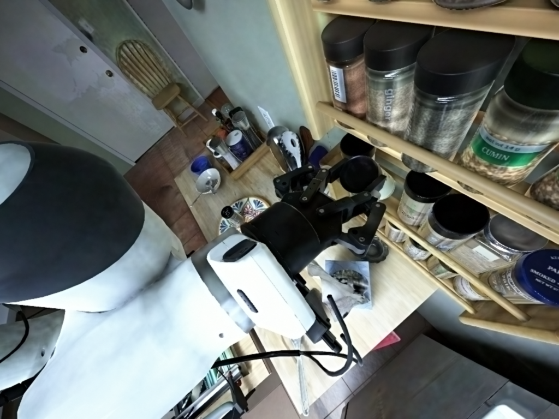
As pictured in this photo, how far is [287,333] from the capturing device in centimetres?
12.8

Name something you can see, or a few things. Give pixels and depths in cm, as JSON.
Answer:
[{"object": "cream bowl", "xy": [212, 175], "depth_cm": 103.8}]

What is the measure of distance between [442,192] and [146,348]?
1.043ft

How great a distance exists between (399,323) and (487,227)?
0.46 meters

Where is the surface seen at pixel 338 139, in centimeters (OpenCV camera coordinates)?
(13.3, -15.7, 45.2)

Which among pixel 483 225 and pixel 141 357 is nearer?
pixel 141 357

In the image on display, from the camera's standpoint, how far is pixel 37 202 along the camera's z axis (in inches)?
3.81

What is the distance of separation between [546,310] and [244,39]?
25.79 inches

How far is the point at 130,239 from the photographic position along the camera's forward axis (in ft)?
0.45

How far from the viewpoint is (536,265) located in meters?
0.18

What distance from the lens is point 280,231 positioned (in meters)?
0.18

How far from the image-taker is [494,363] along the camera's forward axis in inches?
29.88

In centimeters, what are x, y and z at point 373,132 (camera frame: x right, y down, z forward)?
(9.1, -7.5, 19.6)

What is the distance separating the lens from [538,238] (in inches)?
7.49

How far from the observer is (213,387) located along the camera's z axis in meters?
0.66

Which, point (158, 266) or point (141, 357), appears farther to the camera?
point (158, 266)

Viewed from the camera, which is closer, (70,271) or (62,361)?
(70,271)

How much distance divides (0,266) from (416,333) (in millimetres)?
1638
